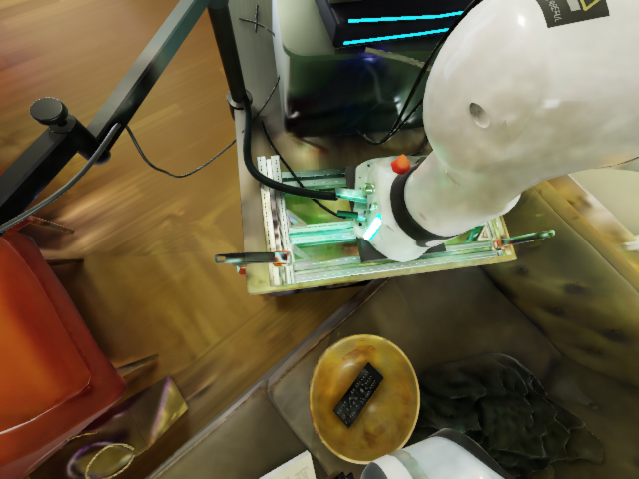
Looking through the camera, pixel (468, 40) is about 0.134 m away.
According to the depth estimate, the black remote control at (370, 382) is 0.689 m from the camera.
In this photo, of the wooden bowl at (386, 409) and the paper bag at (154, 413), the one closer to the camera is the wooden bowl.
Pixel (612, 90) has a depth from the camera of 0.116 m.
